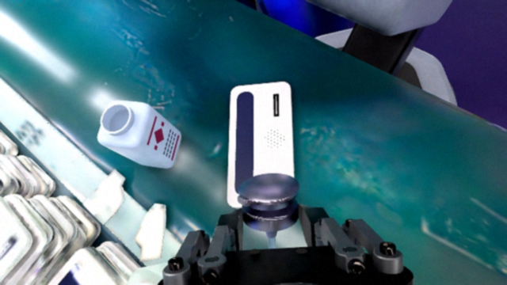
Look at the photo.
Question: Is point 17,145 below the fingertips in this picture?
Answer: No.

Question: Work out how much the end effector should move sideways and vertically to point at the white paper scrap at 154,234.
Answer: Left 0.130 m, down 0.075 m.

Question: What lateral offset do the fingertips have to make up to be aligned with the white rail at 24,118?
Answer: Left 0.356 m.

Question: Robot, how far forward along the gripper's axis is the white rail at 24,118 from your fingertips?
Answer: About 0.252 m.

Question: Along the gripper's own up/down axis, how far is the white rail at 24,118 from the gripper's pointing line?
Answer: Up 0.059 m.

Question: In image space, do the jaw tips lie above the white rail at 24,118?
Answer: No.

